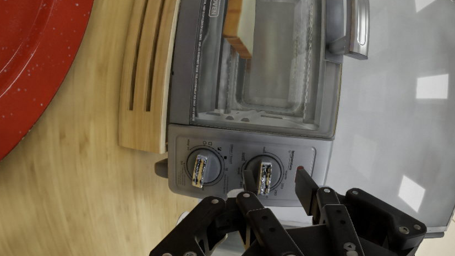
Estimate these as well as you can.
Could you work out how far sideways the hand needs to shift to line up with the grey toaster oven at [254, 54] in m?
left by 0.012 meters
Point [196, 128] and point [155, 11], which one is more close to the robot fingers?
point [196, 128]
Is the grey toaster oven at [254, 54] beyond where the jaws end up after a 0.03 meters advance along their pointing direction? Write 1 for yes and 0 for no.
1
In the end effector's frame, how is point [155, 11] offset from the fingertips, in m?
left by 0.119 meters, up by 0.164 meters, forward by 0.073 meters
